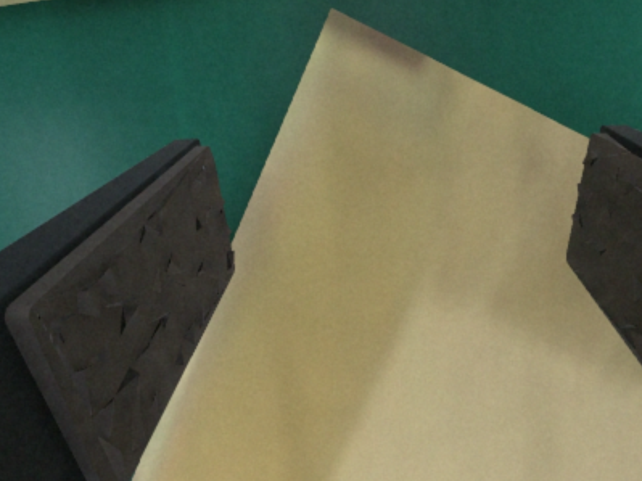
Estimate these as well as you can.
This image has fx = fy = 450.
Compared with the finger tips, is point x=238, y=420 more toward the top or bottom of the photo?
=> bottom
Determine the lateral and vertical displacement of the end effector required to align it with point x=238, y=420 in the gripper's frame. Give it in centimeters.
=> left by 4.4cm, down by 7.7cm
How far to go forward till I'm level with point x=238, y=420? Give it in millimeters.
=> 18mm
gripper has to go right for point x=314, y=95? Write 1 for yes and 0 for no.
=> 0
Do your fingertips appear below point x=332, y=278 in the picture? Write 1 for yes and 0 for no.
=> 0
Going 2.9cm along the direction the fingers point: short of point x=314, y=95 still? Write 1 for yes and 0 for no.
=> 1
